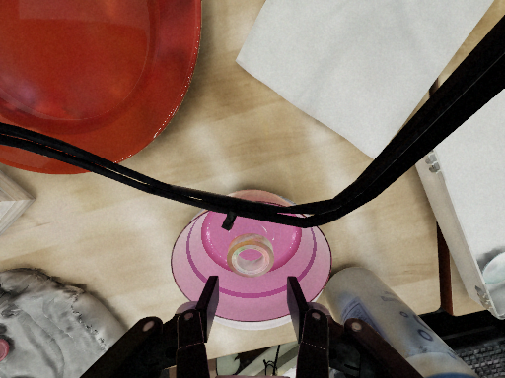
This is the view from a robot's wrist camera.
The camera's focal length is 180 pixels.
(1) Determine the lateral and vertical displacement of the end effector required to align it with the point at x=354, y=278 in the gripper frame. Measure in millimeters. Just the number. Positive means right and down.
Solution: 105, 19
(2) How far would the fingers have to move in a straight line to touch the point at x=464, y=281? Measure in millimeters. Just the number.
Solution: 256
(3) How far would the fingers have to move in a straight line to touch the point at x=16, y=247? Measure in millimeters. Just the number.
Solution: 271
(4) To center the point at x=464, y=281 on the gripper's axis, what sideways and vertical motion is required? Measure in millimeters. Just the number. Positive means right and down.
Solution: 246, 36
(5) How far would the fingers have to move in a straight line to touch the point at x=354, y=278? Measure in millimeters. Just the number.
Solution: 114
